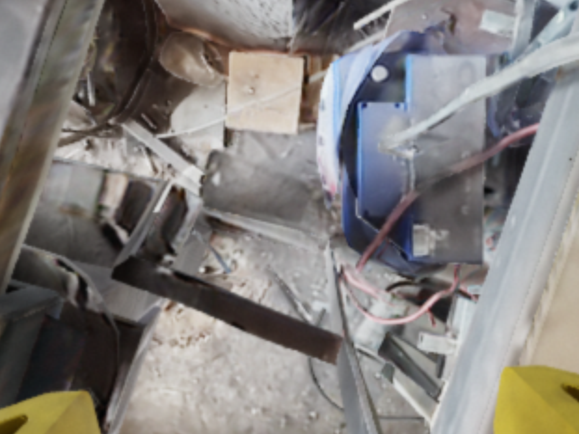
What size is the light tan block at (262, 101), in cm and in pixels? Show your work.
Physical size ≈ 11.8 cm
Opposite edges: (260, 132), (267, 56)
Size in the image = √((267 - 260)² + (132 - 56)²) = 76 px
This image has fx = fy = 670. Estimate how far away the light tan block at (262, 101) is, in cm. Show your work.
Distance from the camera = focal length · physical size / size in the image = 670 · 11.8 / 76 = 104.0 cm
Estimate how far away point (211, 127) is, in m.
1.105
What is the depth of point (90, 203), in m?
0.406
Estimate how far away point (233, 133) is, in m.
1.107
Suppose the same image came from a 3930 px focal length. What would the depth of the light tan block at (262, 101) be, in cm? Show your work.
Distance from the camera = focal length · physical size / size in the image = 3930 · 11.8 / 76 = 610.2 cm
